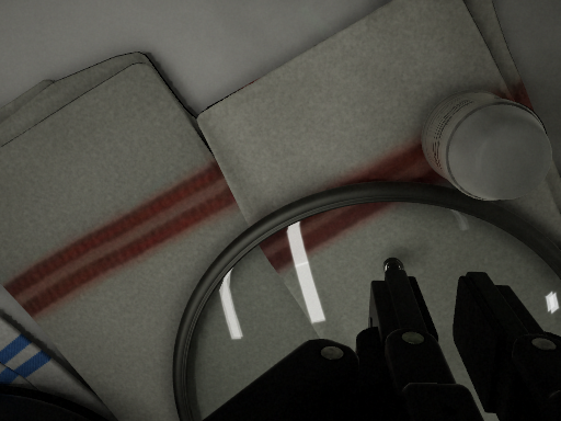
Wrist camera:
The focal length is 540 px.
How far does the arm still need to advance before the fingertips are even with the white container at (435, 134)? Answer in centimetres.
10.1cm
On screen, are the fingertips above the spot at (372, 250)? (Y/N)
N
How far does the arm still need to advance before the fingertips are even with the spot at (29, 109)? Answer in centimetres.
12.7cm
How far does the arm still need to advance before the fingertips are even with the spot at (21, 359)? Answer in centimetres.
12.6cm
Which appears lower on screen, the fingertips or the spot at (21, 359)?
The spot at (21, 359)
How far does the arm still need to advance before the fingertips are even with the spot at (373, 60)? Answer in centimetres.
12.8cm
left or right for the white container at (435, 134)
Right
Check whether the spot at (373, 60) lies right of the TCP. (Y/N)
N
